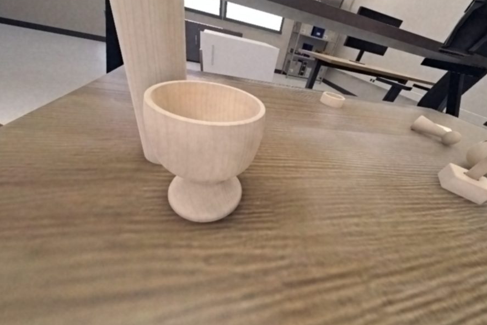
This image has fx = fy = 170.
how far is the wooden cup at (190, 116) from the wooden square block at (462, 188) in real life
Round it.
23 cm
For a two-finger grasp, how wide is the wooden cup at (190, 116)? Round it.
4 cm
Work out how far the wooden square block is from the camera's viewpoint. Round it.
15 cm
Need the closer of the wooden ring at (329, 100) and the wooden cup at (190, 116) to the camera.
The wooden cup
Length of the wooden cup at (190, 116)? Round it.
7 cm
